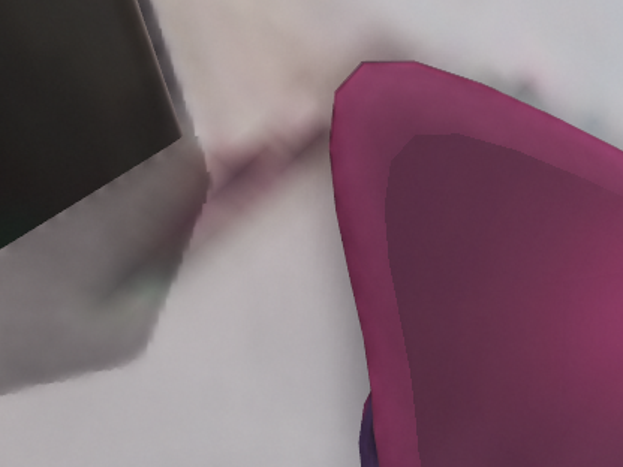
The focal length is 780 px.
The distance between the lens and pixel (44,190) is 99 mm.
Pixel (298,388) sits 160 mm from the camera.
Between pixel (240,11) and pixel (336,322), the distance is 60 mm.
